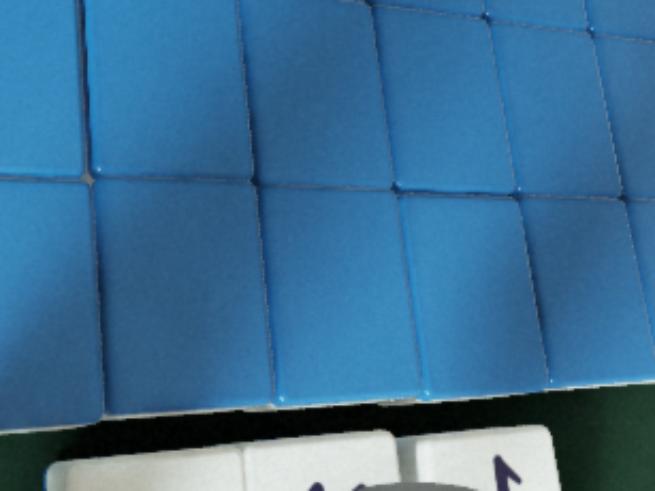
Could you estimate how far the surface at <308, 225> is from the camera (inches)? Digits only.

7.0

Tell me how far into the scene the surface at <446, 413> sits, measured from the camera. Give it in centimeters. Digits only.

21.1

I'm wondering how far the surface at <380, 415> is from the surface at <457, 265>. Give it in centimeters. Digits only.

3.9

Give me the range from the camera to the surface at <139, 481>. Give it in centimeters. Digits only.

14.9

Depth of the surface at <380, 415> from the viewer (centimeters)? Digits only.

20.2

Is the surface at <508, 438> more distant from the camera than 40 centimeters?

no

